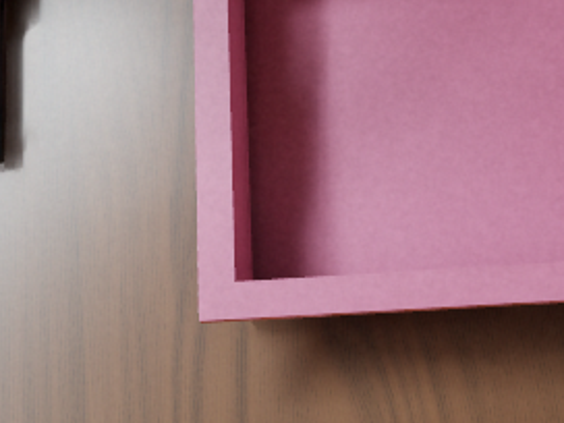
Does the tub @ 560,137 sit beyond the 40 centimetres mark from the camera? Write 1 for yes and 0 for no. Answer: 1
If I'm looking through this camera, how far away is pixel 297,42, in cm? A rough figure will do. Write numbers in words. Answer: eighty-five centimetres
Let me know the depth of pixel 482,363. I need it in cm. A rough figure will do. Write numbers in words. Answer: seventy-eight centimetres
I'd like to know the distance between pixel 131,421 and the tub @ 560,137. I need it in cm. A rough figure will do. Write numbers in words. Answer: thirty-three centimetres
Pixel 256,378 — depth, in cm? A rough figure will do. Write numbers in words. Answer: eighty centimetres
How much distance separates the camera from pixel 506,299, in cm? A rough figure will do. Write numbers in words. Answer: seventy-one centimetres
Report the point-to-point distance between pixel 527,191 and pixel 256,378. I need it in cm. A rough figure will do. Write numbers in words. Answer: twenty-one centimetres
